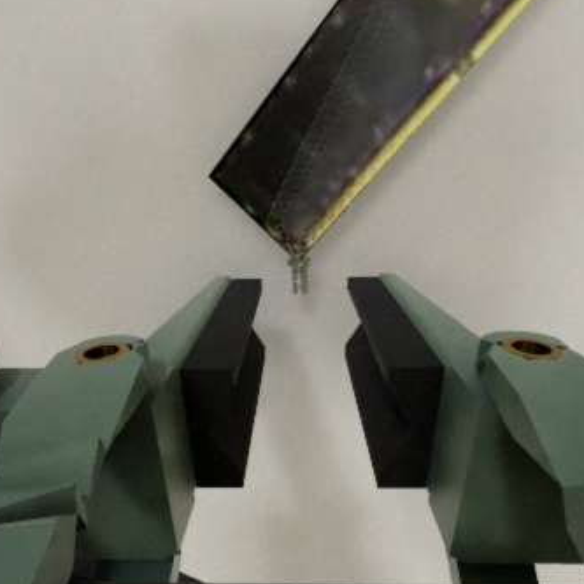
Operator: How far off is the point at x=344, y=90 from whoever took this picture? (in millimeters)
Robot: Around 99 millimetres.
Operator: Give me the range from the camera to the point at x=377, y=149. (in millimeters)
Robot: Approximately 102 millimetres.
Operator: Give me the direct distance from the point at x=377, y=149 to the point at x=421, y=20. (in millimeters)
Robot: About 25 millimetres apart.
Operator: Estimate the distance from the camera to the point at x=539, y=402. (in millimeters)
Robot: That's 35 millimetres.
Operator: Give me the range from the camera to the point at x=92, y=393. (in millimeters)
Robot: I'd estimate 38 millimetres.
